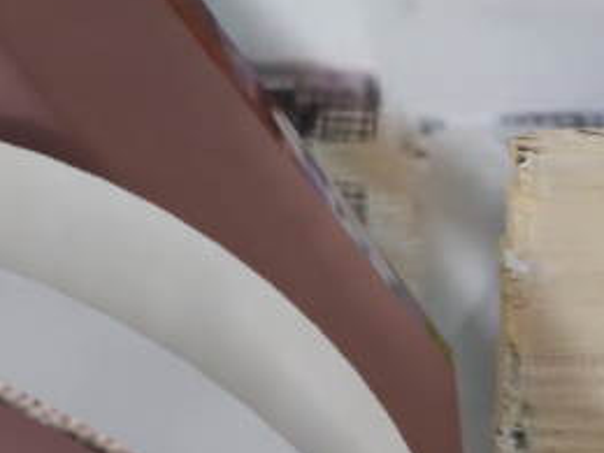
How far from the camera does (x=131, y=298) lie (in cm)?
8.5

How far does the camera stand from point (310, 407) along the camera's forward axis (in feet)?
0.30

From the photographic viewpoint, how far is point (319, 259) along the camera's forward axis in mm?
153

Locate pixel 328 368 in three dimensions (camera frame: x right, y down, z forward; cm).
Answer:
(0.2, 1.0, 9.8)

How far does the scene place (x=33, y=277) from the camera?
8.2 centimetres

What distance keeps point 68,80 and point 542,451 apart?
0.08m

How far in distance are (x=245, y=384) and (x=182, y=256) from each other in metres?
0.01

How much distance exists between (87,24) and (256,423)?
0.185ft

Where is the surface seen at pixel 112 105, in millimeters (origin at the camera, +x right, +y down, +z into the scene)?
(-17, -11, 122)

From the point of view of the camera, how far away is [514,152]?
0.15m

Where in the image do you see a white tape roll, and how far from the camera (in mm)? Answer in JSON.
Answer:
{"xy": [135, 384], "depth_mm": 84}

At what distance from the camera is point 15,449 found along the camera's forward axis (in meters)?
0.12

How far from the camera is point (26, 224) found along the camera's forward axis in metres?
0.09

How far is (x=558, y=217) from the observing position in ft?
0.50
